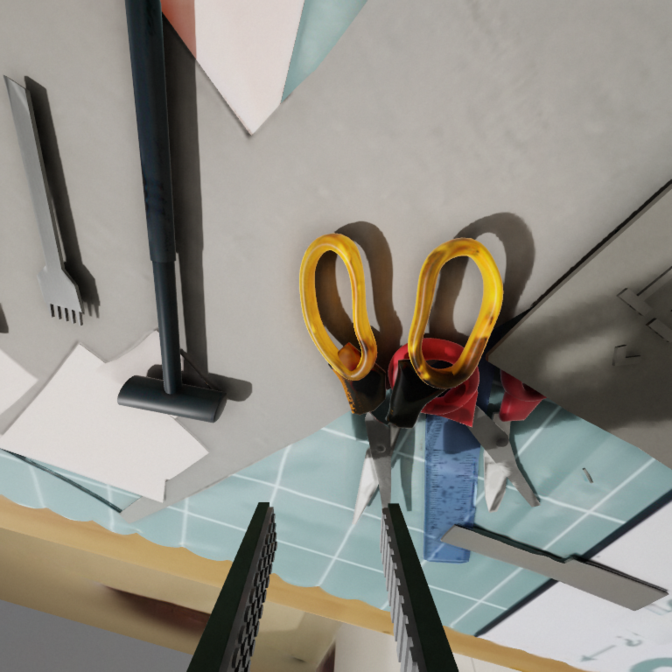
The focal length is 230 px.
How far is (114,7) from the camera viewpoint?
7.5 cm

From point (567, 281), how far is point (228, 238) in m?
0.133

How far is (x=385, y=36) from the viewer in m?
0.071

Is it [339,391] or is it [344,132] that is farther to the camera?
[339,391]

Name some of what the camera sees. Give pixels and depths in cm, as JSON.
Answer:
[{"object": "long grey strip", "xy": [577, 573], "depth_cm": 15.6}, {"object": "orange-handled scissors", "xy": [359, 394], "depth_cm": 10.3}, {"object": "grey stitching fork", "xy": [64, 293], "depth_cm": 10.9}, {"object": "red-handled scissors", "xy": [499, 447], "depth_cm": 12.2}, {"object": "white paper sheet", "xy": [112, 447], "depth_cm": 15.3}, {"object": "small black hammer", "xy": [154, 389], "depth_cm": 11.6}]

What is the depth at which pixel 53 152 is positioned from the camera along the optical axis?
0.093m

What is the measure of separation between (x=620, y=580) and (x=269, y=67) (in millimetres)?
344

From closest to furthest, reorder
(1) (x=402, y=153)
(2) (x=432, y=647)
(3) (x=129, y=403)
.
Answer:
(2) (x=432, y=647)
(1) (x=402, y=153)
(3) (x=129, y=403)

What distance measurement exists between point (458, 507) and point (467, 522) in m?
0.017

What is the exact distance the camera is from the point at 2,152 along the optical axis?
9.5cm

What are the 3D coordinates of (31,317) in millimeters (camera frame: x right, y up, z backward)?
(-164, 10, -123)

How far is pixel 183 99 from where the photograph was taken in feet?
0.270

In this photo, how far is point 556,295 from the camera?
8.4 centimetres

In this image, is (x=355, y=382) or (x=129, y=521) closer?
(x=355, y=382)

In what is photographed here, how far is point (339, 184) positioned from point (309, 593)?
317mm

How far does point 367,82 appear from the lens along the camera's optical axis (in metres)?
0.076

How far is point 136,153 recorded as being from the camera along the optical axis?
9.0cm

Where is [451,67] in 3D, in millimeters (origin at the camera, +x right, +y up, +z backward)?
(36, 84, -72)
